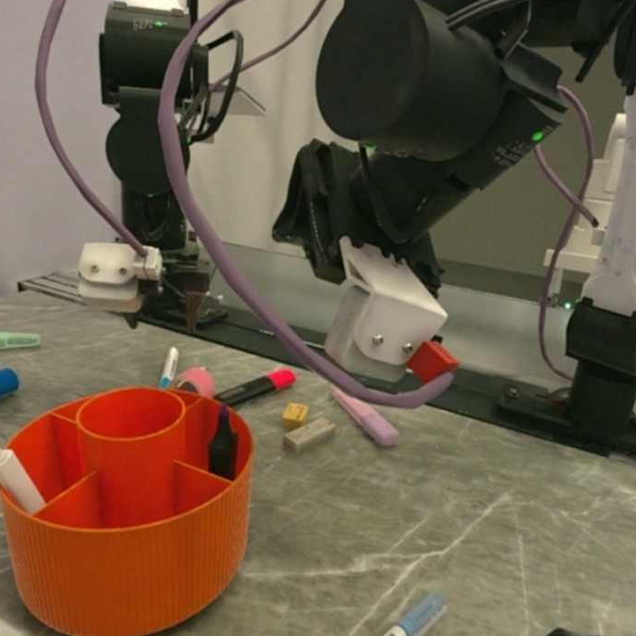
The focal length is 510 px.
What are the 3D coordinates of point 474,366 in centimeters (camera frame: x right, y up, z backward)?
(21.6, -6.7, -70.7)

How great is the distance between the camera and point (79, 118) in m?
0.944

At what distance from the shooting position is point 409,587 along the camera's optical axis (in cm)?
35.0

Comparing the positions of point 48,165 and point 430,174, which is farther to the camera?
point 48,165

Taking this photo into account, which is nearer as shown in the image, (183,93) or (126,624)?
(126,624)

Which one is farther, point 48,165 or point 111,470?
point 48,165

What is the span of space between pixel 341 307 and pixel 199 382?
0.958ft

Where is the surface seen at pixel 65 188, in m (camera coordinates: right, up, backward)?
(-0.471, 0.242, -0.951)

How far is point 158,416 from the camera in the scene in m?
0.343

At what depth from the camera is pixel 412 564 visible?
369 mm

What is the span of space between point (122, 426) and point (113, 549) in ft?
0.335

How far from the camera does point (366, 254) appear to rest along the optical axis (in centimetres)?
28.7

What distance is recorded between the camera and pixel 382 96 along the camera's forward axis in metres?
0.201

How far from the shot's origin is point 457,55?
198 millimetres

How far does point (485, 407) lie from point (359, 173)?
1.290 feet

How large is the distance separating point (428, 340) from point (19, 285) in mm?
851

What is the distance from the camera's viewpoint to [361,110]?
8.22 inches
